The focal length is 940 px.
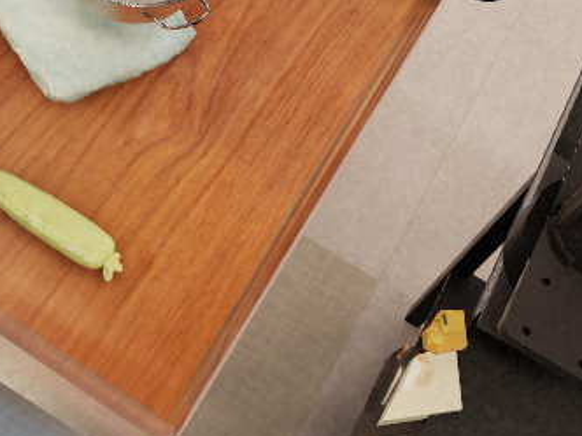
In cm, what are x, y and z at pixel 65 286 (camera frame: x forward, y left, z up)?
(54.3, 13.0, -3.9)

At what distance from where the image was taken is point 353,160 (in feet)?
4.827

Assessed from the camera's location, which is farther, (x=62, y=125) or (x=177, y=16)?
(x=177, y=16)

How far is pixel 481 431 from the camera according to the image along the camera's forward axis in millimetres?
608

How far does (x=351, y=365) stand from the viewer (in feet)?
4.296

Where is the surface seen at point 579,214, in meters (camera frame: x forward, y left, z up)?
(0.589, -0.182, 0.002)

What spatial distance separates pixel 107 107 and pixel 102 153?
0.035 m

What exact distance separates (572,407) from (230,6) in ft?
1.202

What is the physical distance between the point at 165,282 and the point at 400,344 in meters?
0.829

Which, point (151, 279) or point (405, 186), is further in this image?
point (405, 186)

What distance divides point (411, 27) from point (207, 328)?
293 millimetres

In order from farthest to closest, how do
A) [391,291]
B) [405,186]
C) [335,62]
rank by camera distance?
[405,186], [391,291], [335,62]

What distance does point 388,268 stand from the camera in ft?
4.578

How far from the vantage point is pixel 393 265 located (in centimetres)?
140.0

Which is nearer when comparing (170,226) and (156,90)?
(170,226)

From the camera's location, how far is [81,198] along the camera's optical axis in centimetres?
57.1

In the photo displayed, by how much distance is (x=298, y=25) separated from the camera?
67.7cm

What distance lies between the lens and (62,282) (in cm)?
54.4

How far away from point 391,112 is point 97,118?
0.984 metres

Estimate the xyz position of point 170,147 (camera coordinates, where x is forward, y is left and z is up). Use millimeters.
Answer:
(603, 77, 45)

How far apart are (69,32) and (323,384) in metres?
0.778

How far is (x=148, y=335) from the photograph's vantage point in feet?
1.778

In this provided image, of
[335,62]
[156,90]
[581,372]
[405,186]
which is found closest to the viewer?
[581,372]
